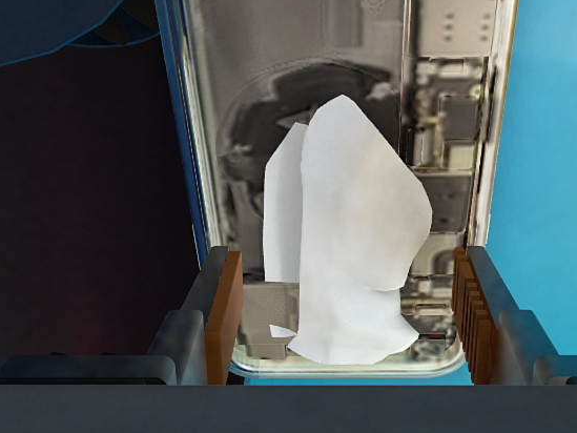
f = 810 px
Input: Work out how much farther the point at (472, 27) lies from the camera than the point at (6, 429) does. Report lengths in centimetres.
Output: 6.2 cm
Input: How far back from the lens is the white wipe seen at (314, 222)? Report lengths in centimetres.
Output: 18.6 cm
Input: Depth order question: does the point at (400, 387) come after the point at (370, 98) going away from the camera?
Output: nope
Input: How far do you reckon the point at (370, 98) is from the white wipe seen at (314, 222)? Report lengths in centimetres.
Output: 3.1 cm
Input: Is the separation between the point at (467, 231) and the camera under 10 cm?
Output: nope
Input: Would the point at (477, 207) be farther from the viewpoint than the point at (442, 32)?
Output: yep
